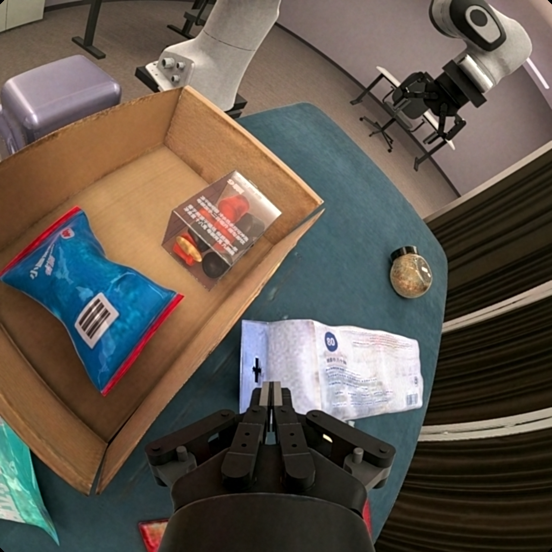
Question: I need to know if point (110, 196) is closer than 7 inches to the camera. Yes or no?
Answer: no

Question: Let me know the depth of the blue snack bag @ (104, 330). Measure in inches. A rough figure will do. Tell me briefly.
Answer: The camera is 8 inches from the blue snack bag @ (104, 330).

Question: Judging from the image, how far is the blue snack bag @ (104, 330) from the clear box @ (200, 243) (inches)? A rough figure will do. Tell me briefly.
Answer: Close to 5 inches.

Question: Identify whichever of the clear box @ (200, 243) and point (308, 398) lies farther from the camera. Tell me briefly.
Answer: the clear box @ (200, 243)

